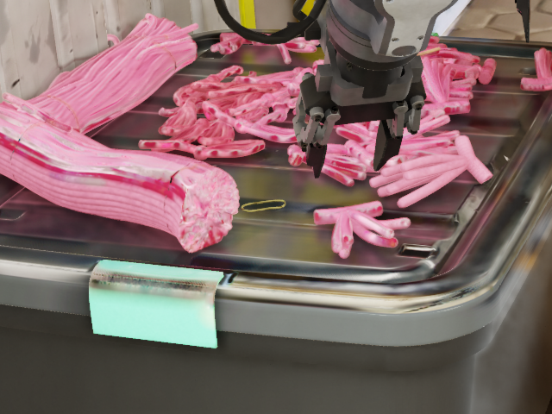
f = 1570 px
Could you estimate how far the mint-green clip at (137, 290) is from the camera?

About 119.8 centimeters.

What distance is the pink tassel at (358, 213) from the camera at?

It's roughly 125.9 centimeters from the lens.

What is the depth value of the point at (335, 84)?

Depth: 113.0 centimeters.

